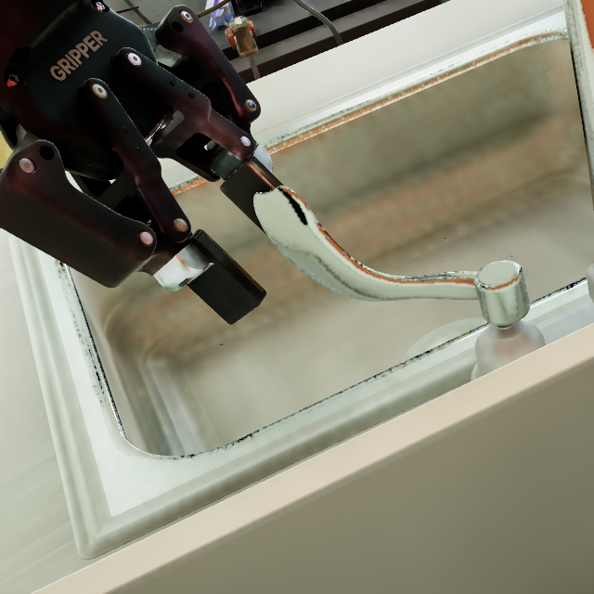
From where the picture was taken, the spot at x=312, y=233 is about 407 millimeters away.
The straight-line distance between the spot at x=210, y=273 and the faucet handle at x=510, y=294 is 114 millimeters.
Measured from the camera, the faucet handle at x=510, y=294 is 376 millimeters away.
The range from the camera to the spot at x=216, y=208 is 728 millimeters.
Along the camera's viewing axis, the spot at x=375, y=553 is 273 millimeters out.
